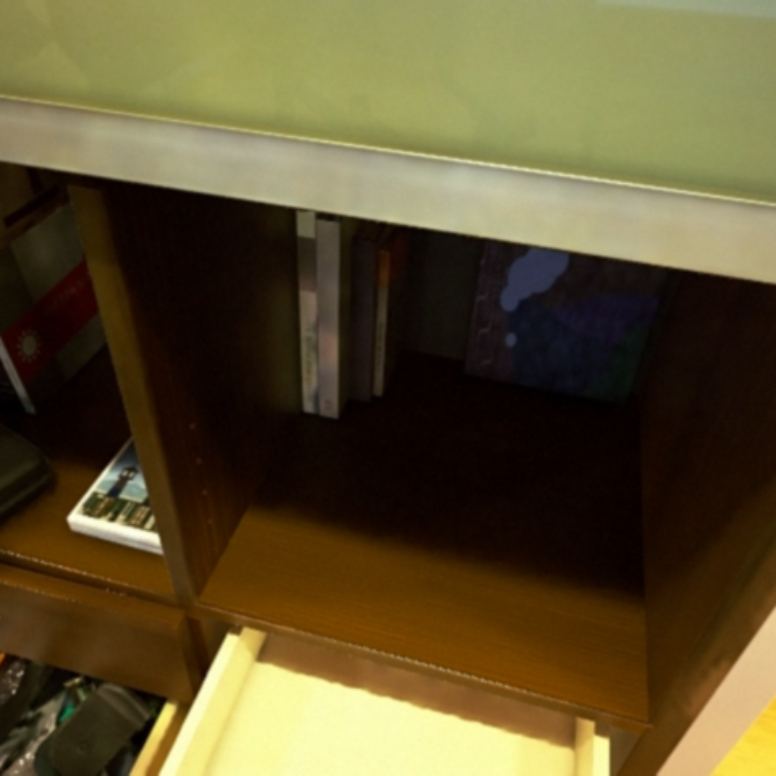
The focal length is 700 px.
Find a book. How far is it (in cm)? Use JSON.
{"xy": [332, 256], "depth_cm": 56.8}
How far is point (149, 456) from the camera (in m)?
0.424
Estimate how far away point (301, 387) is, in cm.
67.9
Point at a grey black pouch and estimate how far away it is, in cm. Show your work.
Location: (89, 754)
Edges: (67, 716), (110, 759)
Apparent span = √((110 − 67)² + (759 − 716)²) = 61 px
Real span ≈ 5.5 cm
Distance = focal length × real span / apparent span = 700 × 5.5 / 61 = 63.1 cm
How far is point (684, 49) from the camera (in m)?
0.210
